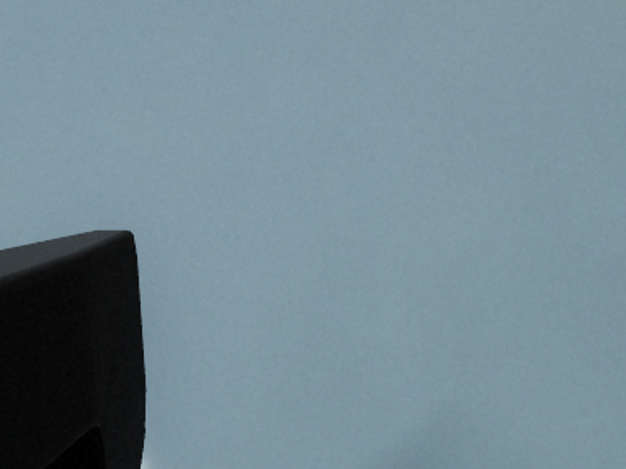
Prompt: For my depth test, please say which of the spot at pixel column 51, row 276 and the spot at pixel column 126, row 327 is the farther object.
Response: The spot at pixel column 126, row 327.

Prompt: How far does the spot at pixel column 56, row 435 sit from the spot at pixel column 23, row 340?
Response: 0.008 metres.

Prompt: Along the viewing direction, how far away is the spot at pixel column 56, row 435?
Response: 0.068 metres.

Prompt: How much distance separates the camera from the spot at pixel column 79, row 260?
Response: 0.071 metres.

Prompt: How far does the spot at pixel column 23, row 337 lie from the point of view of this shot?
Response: 0.062 metres.

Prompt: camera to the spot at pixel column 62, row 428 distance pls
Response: 0.069 metres.

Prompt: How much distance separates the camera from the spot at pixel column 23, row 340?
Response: 0.062 metres.

